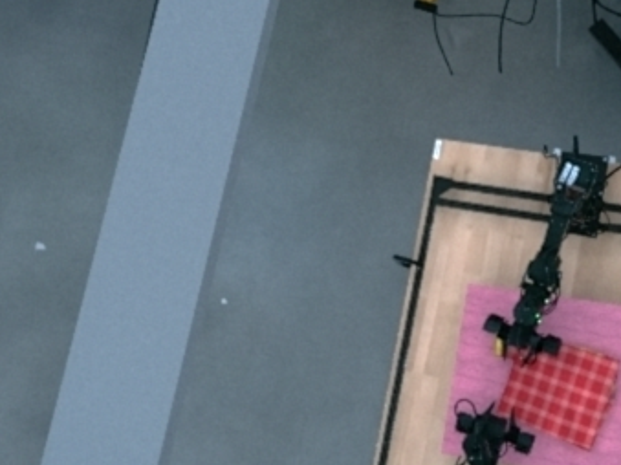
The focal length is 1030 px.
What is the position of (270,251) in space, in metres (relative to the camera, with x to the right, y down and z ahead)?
(-0.145, 0.070, 3.735)

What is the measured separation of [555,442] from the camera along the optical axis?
241.7cm

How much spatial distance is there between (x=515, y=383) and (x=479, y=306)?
0.691 ft

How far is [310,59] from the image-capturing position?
12.638 feet

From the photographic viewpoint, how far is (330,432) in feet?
11.636

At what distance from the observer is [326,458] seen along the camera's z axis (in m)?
3.531

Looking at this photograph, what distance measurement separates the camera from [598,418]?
2.387m

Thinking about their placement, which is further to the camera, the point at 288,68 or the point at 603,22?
the point at 288,68

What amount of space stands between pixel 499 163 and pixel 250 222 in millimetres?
1309

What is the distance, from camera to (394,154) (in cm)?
369.8

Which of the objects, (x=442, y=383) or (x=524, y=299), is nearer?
(x=524, y=299)

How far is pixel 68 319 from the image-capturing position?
3.868m

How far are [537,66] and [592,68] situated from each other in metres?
0.192

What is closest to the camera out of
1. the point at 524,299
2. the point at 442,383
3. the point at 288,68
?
the point at 524,299

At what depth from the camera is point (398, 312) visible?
3577mm

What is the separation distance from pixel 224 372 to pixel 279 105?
3.297 feet

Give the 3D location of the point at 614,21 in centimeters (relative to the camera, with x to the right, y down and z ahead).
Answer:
(107.6, -74.9, 360.7)

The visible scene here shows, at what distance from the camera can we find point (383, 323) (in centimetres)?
358.1

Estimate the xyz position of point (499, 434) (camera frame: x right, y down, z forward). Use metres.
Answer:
(0.428, 0.460, 2.301)

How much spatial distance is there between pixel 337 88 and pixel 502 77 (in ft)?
1.978

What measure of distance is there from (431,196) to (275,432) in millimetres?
1280

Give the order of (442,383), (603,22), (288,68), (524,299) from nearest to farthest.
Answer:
(524,299), (442,383), (603,22), (288,68)
